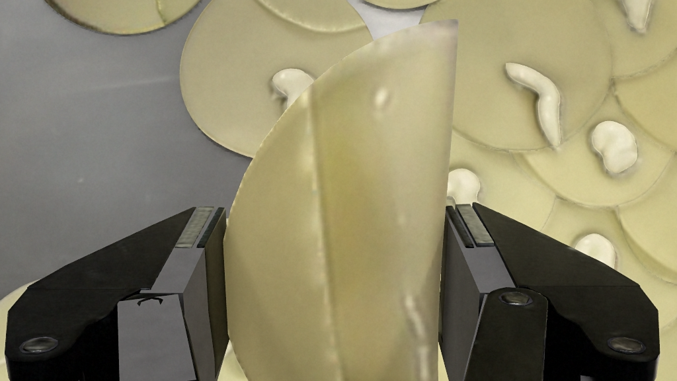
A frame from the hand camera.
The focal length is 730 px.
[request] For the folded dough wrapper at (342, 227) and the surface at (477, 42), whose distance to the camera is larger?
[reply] the surface at (477, 42)
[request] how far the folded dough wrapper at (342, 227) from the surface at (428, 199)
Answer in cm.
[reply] 1.6 cm
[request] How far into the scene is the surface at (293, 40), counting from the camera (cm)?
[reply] 32.5 cm
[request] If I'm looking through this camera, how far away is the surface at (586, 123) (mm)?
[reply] 330 mm
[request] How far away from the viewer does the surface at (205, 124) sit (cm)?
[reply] 31.6 cm
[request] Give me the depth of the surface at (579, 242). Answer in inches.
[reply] 12.6 in
